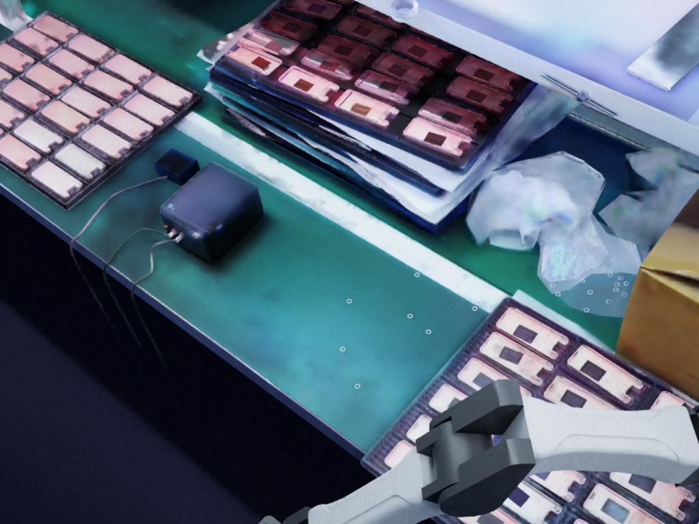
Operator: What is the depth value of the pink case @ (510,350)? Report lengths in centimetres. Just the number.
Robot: 132
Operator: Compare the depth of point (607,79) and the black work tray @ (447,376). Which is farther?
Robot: black work tray @ (447,376)
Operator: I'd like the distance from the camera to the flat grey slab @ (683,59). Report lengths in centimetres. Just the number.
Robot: 98
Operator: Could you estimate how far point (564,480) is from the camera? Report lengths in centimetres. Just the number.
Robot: 119
